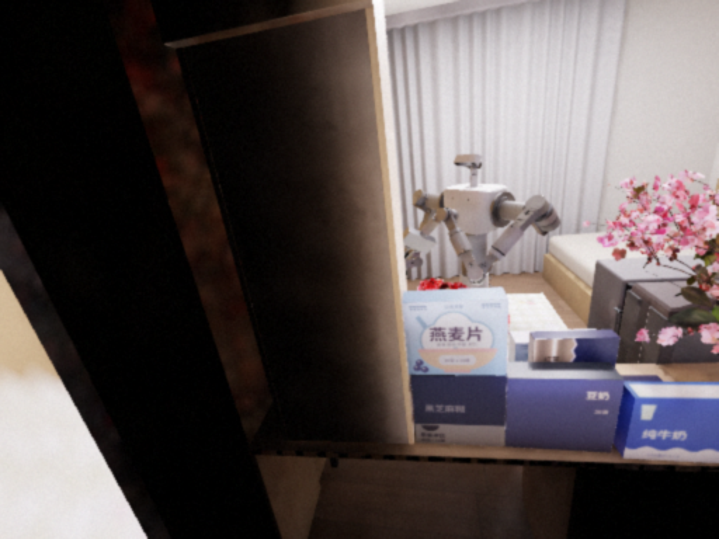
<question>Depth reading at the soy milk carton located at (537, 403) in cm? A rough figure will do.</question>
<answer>Roughly 93 centimetres.</answer>
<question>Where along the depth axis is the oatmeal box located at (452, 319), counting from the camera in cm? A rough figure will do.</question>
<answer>Close to 88 centimetres.</answer>
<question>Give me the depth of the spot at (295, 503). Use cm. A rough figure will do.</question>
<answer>About 142 centimetres from the camera.</answer>
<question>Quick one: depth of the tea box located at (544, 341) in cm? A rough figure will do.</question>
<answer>Estimated at 95 centimetres.</answer>
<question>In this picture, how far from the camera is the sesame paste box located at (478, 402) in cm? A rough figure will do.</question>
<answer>I'd say 96 centimetres.</answer>
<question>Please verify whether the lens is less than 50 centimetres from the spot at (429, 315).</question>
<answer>No</answer>
